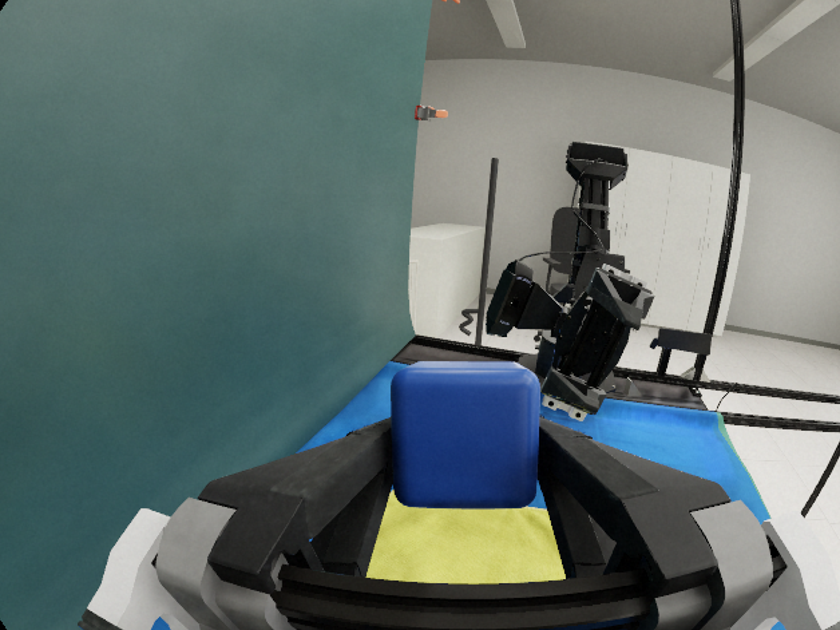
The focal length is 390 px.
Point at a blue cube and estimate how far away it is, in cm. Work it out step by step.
Pixel: (472, 436)
Edge pixels: (392, 435), (539, 435)
Span in the image = 539 - 392 = 147 px
Actual span ~ 4.4 cm
Distance = focal length * actual span / span in the image = 390 * 4.4 / 147 = 11.7 cm
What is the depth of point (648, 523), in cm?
5.8
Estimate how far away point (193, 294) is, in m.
0.328
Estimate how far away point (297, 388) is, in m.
0.530
